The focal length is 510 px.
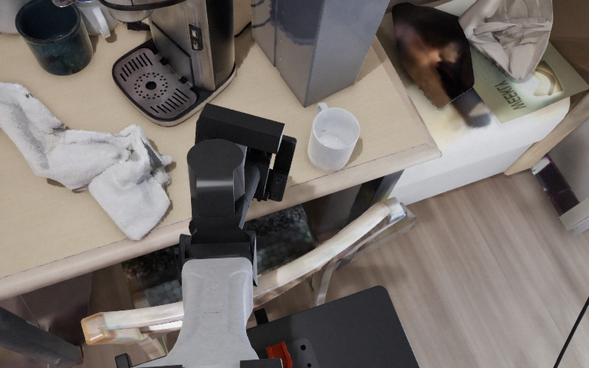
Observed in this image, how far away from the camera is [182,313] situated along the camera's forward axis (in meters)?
0.655

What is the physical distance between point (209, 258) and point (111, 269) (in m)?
1.174

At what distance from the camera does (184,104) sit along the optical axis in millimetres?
888

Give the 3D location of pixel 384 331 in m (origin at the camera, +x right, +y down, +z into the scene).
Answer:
(0.134, 0.219, 0.765)

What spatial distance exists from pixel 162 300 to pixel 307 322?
420 mm

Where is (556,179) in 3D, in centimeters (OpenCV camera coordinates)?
(88.0, -1.4, 173.0)

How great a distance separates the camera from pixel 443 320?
1572 mm

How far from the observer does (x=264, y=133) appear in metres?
0.553

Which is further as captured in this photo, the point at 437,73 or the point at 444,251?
the point at 444,251

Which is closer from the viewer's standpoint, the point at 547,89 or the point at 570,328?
the point at 547,89

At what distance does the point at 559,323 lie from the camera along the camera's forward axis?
160.2 centimetres

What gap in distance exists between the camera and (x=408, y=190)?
1526 millimetres

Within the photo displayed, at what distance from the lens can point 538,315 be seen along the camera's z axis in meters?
1.607

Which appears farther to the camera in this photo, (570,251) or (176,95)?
(570,251)

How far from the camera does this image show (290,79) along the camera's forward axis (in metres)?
0.918

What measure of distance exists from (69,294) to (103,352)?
19.9 centimetres

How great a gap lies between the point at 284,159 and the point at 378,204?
182mm
